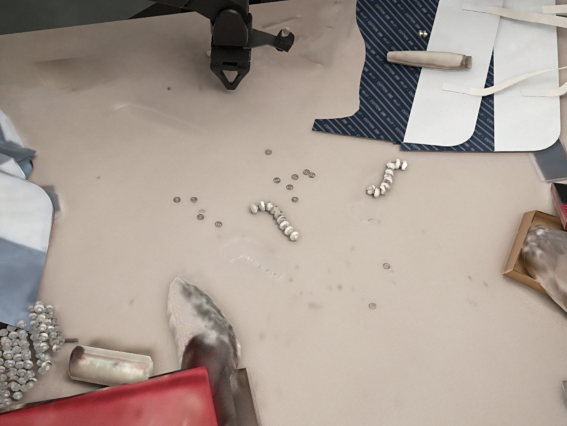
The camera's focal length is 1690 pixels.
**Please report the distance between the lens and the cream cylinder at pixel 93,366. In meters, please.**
About 2.52 m

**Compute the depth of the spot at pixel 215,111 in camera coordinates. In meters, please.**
About 2.91 m

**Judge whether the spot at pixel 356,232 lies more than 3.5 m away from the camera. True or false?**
False

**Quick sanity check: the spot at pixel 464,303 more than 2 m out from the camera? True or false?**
True

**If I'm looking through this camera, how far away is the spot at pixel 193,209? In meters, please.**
About 2.77 m

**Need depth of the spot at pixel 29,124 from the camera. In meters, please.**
About 2.88 m

